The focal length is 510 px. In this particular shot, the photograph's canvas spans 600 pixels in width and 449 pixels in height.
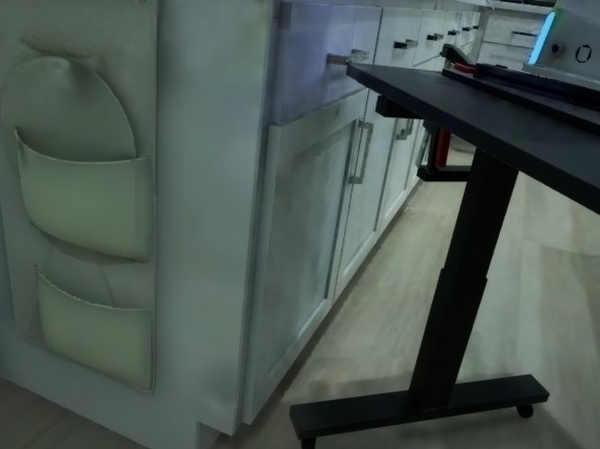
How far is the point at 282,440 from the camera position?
112.1cm

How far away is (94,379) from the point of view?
1.055 meters

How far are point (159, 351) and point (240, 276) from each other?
0.260 m

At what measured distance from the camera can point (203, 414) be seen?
96.1 centimetres

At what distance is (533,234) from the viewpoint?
2.314 metres

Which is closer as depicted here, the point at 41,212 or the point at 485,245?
the point at 41,212

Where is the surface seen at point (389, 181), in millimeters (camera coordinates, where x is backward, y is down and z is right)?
(-1660, -138, 287)

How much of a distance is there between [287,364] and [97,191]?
0.549 meters

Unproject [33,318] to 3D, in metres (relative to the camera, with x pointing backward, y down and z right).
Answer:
(-1.058, 0.193, -0.544)

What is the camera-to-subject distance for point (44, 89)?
0.806 metres

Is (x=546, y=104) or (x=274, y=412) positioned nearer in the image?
(x=546, y=104)

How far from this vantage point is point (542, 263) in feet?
6.754

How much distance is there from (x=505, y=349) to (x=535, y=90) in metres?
0.998

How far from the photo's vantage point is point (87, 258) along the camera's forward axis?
3.054 feet

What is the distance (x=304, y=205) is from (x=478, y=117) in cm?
42.2

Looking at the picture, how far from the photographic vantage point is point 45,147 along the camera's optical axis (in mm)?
849

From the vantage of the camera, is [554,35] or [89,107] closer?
[554,35]
